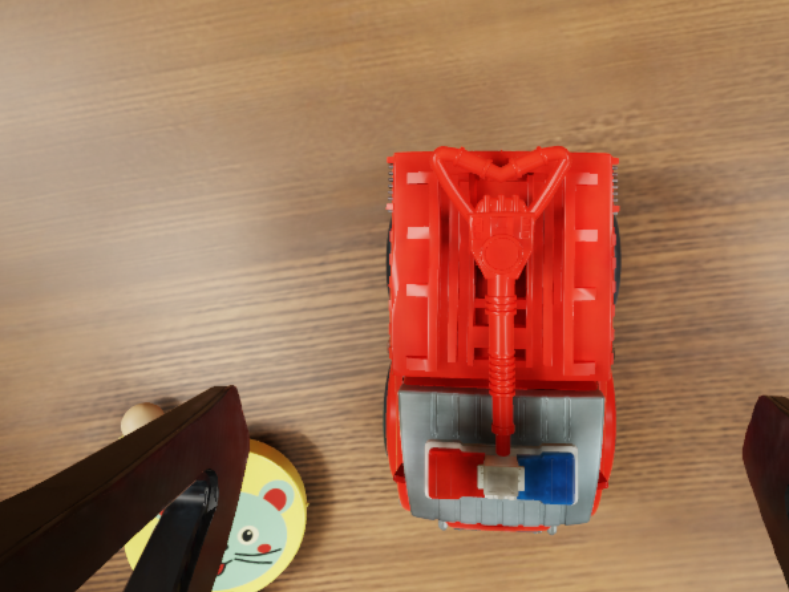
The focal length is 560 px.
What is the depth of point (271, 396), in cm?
18.0
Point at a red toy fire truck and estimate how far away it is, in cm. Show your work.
Position in the image: (473, 409)
Endpoints: (499, 530), (505, 151)
Apparent size = √((505 - 499)² + (530 - 151)²) = 379 px
Real size ≈ 7.6 cm
Depth = focal length × real size / apparent size = 560 × 7.6 / 379 = 11.2 cm
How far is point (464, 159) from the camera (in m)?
0.099
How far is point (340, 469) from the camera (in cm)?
17.9
